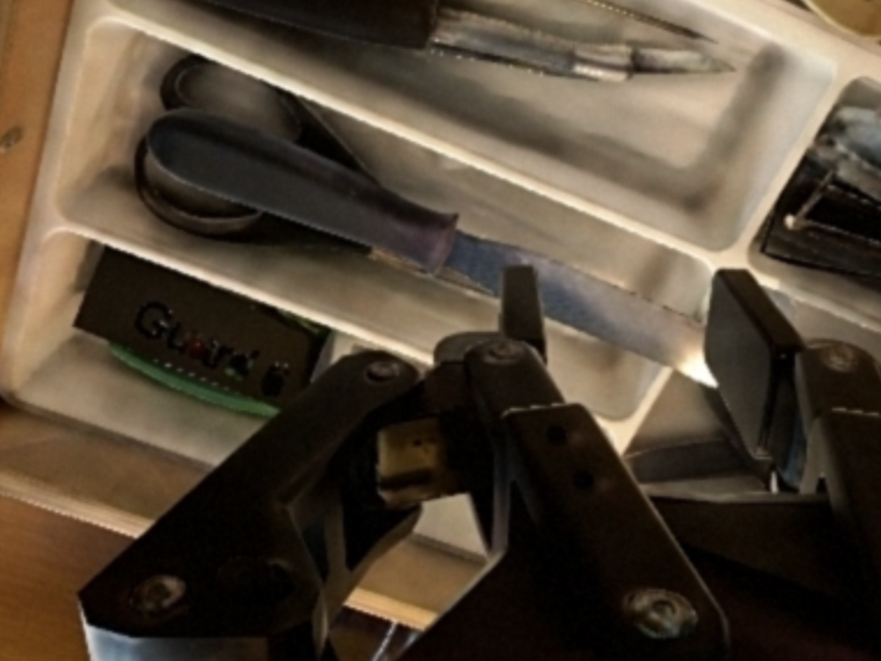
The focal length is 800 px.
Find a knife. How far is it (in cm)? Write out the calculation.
Location: (346, 193)
Edge pixels: (426, 271), (448, 213)
Apparent size = sqrt((448 - 426)^2 + (271 - 213)^2) = 62 px
True size: about 2.7 cm
Depth = focal length * true size / apparent size = 800 * 2.7 / 62 = 34.8 cm
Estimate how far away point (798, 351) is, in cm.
13.1
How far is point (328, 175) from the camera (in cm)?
33.1
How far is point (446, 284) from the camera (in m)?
0.389
